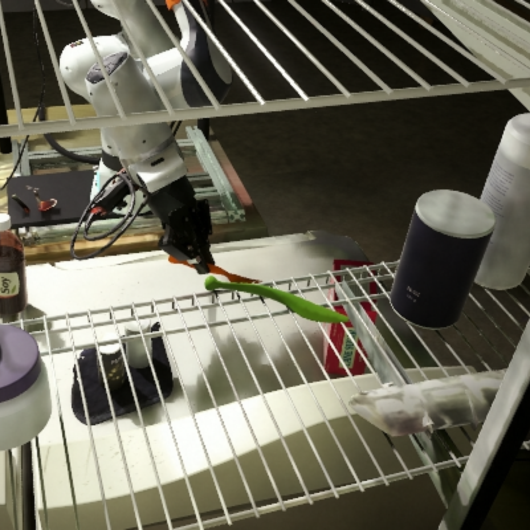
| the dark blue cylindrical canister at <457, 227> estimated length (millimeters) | 157 |
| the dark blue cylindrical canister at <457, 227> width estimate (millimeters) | 80 |
